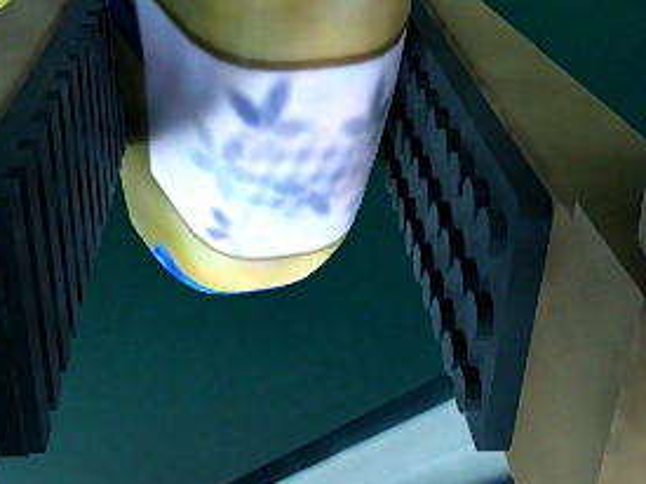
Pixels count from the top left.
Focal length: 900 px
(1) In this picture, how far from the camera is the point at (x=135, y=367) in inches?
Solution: 14.1 in.
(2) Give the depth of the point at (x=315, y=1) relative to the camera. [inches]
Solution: 2.7 in.
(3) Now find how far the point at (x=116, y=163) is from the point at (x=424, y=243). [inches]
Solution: 1.4 in.
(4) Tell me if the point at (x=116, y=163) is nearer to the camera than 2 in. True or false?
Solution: False.
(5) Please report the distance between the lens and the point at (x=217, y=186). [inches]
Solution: 3.2 in.
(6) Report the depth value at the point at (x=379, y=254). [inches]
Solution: 11.5 in.
